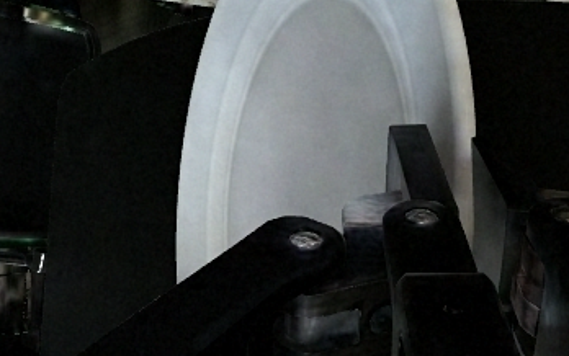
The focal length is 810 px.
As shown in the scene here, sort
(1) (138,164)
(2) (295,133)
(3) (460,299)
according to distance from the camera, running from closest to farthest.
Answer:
(3) (460,299) → (2) (295,133) → (1) (138,164)

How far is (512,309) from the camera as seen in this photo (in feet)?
0.472

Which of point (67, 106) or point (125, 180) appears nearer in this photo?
point (125, 180)

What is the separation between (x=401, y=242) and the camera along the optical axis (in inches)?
4.71

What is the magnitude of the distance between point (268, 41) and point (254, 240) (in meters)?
0.166

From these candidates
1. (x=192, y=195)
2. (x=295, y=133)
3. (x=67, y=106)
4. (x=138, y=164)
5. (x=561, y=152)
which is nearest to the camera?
(x=561, y=152)

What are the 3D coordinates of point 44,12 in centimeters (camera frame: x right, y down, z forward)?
(-36.3, -25.2, 122.3)

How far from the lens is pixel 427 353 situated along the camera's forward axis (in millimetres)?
91

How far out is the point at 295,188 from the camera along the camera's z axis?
9.87 inches

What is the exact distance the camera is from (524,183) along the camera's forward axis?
0.142 meters

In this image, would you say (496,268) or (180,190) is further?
(180,190)

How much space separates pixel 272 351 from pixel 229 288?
2.8cm

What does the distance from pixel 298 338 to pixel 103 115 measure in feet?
1.031

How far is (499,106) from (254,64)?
4.21 inches

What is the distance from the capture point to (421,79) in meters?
0.179

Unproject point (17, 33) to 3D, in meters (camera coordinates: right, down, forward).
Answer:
(-0.402, -0.218, 1.214)

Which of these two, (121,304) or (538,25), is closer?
(538,25)

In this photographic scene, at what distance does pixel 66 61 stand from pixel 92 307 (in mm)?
909

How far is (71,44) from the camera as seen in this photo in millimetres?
1258

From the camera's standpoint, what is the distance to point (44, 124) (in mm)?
1251

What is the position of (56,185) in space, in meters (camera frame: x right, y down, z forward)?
(-0.133, 0.004, 0.472)

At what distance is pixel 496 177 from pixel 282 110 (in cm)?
12.8

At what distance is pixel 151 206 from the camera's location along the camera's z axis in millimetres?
366
